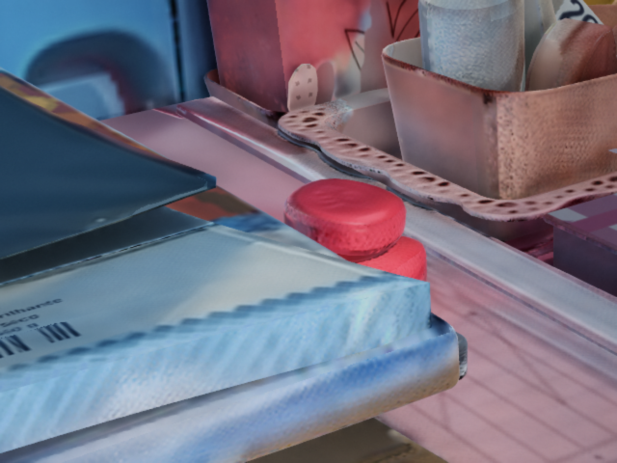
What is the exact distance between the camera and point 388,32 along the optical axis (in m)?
0.58

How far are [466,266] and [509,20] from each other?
9.5cm

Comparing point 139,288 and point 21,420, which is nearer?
point 21,420

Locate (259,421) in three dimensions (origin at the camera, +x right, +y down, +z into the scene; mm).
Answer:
(-10, 37, 285)

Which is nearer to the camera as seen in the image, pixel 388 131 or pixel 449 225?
pixel 449 225

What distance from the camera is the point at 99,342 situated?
0.28 meters

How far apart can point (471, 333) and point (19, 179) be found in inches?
5.04

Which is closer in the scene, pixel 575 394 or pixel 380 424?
pixel 380 424

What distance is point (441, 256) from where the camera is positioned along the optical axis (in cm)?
44.3

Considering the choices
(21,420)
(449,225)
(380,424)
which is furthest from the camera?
(449,225)

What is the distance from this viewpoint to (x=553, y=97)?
465 mm

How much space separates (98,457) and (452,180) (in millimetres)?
259

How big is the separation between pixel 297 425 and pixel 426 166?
0.24 m

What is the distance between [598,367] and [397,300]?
0.323ft

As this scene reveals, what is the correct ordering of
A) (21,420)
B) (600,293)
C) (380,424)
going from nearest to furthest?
(21,420), (380,424), (600,293)

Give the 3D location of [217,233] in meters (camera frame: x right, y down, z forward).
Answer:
(-0.021, 0.001, 0.338)

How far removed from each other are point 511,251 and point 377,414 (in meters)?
0.15

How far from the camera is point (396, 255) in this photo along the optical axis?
0.41 metres

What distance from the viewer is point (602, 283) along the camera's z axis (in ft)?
1.42

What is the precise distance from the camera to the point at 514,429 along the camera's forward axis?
1.138 feet

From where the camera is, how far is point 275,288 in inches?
11.75

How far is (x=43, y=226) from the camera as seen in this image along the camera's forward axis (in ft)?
1.09

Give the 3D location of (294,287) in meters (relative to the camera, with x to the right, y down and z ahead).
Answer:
(-0.003, 0.012, 0.299)
